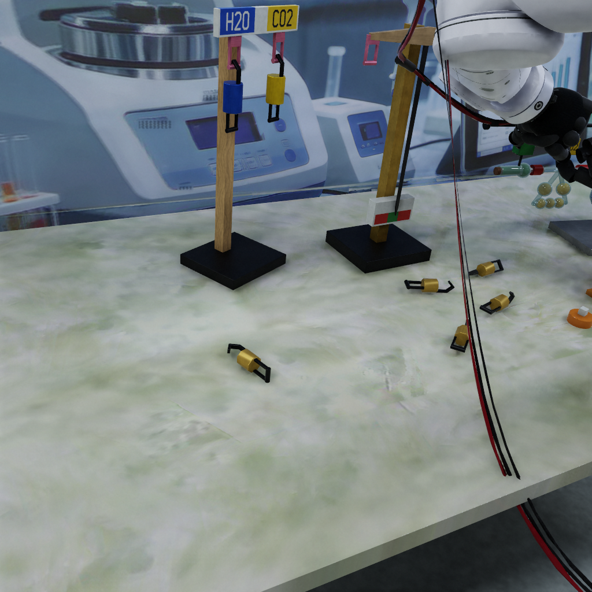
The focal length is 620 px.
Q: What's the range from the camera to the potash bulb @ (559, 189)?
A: 106.7 centimetres
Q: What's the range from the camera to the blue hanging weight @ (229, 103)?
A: 77.0 centimetres
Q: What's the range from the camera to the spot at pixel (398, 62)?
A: 77.4 centimetres
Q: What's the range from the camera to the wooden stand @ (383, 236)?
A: 101.4 centimetres
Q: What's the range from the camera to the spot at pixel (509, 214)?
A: 123.5 centimetres
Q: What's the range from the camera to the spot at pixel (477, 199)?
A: 129.6 centimetres
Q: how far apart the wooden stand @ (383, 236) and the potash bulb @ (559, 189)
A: 32.8 centimetres
